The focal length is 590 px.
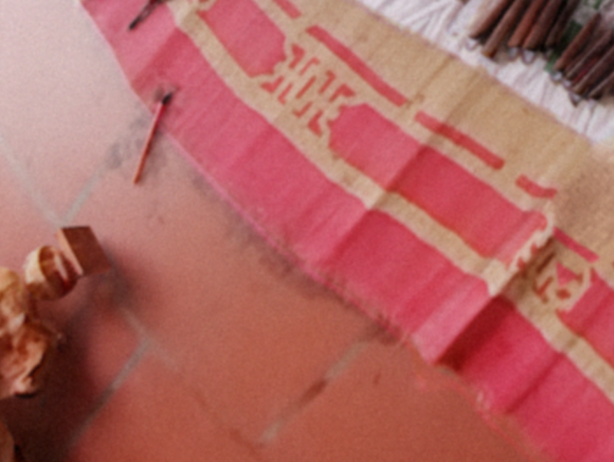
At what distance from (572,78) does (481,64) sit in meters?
0.130

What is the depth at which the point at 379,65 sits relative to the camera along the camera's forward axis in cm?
83.6

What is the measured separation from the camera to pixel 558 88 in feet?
2.464

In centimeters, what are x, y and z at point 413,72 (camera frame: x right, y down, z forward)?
(14.8, -22.6, 81.9)

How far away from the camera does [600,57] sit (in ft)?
2.360

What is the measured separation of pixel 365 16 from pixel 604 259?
1.624 ft

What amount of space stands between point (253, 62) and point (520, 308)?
542 millimetres

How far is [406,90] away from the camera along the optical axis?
82.4 cm

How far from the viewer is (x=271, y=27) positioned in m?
0.883

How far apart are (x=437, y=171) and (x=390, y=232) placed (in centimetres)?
11.0

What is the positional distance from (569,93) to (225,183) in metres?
0.526

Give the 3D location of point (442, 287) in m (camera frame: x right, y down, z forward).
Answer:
(0.191, 0.081, 0.825)

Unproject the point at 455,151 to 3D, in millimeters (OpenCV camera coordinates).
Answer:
(207, -111, 808)

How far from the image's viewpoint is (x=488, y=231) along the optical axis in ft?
2.634

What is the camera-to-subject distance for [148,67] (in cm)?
94.8

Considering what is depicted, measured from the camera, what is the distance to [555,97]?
754 millimetres

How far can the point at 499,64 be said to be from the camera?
30.46 inches
